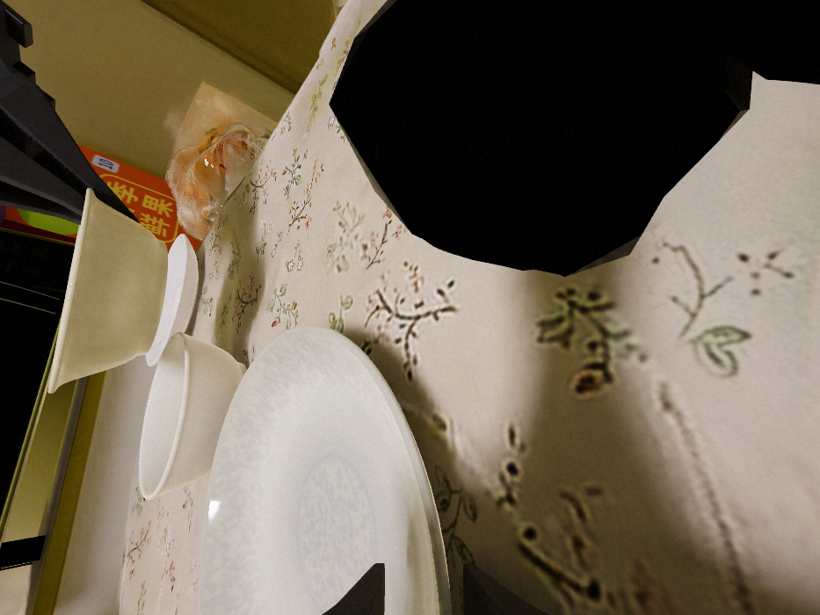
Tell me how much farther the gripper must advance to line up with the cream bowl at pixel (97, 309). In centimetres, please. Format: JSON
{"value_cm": 6.5}
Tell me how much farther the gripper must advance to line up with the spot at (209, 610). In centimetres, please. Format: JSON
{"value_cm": 7.9}
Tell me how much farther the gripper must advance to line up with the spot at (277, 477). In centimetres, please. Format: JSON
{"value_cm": 9.3}
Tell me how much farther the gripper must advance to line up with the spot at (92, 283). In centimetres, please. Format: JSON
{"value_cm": 6.2}
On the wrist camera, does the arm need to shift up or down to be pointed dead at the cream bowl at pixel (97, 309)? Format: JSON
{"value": "up"}
